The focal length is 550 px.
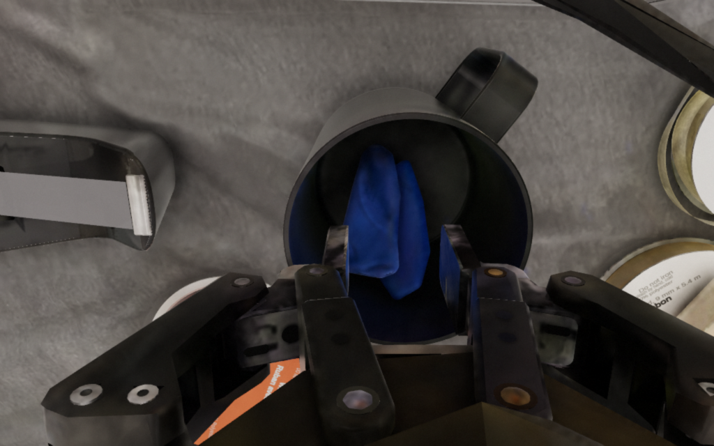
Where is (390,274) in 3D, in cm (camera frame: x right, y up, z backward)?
(1.3, -2.0, -21.6)

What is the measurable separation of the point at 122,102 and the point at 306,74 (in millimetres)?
91

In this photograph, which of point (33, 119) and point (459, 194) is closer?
point (459, 194)

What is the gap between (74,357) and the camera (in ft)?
1.049

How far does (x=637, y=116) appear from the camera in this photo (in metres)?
0.272

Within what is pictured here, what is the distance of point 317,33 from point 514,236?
13.6 cm

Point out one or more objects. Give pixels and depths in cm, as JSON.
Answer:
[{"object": "black tape dispenser", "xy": [100, 174], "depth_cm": 23.5}]

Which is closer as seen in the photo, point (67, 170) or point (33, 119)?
point (67, 170)

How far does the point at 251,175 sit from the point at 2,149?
10.6cm

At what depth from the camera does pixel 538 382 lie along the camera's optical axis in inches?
3.67

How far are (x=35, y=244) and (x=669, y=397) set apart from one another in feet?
0.814

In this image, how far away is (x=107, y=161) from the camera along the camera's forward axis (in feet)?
0.746

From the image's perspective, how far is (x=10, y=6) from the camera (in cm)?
25.6

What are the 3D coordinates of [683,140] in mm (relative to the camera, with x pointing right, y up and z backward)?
(156, 40, -265)

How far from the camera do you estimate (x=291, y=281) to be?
5.92 inches

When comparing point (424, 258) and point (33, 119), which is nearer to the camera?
point (424, 258)

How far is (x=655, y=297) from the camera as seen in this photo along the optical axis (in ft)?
0.928

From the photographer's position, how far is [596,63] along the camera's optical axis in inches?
10.42
